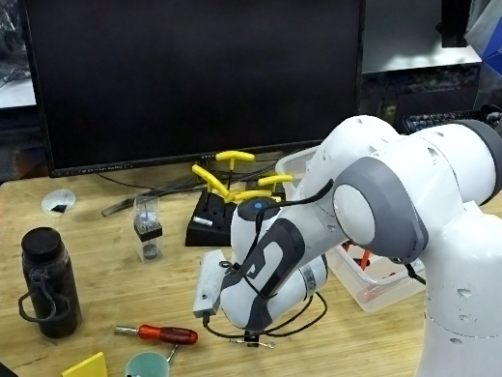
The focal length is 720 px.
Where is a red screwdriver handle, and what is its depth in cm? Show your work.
Pixel: (161, 333)
Edge pixels: (115, 327), (197, 338)
Size in pixels = sqrt((197 - 115)^2 + (338 - 327)^2) = 83 px
True size: about 16.5 cm
Distance = focal length * true size / size in pixels = 720 * 16.5 / 83 = 143.1 cm
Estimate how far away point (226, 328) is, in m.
1.409
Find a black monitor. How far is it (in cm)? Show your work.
Pixel: (216, 35)
Edge pixels: (32, 81), (362, 61)
Size in pixels = sqrt((362 - 32)^2 + (81 - 61)^2) = 331 px
True size: about 72.1 cm
Distance = focal length * true size / size in pixels = 720 * 72.1 / 331 = 156.8 cm
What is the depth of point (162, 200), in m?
1.663
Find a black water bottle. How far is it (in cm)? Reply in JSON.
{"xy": [58, 304], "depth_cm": 130.0}
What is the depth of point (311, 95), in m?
1.658
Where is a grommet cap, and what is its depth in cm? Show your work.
Pixel: (54, 204)
Edge pixels: (42, 198), (75, 202)
Size in pixels = sqrt((75 - 42)^2 + (202 - 198)^2) = 33 px
True size: about 7.6 cm
Distance = focal length * true size / size in pixels = 720 * 7.6 / 33 = 165.8 cm
